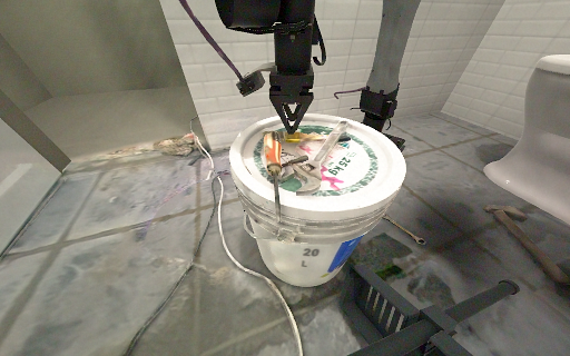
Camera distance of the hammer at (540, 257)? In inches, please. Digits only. 19.0
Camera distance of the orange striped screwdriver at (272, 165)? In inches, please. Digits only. 10.0
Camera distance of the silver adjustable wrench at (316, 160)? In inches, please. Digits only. 11.6
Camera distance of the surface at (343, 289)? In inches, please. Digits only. 15.6
